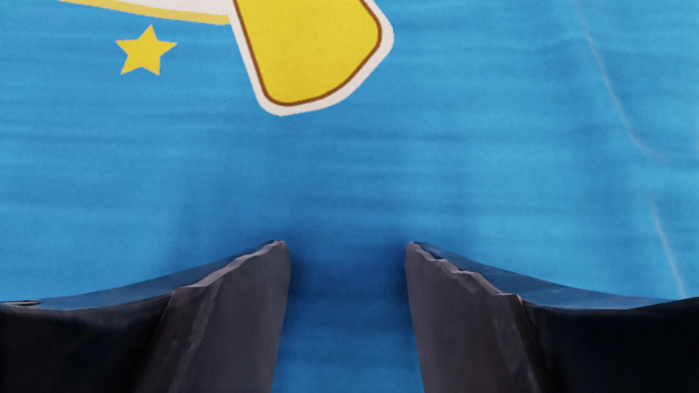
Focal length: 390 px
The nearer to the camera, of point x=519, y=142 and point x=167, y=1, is point x=519, y=142.
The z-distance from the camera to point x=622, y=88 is 13 cm.
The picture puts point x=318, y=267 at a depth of 12 cm.
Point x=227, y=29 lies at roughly 14 cm from the camera.
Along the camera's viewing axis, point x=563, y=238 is 12 cm out.
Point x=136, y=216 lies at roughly 12 cm from the camera.
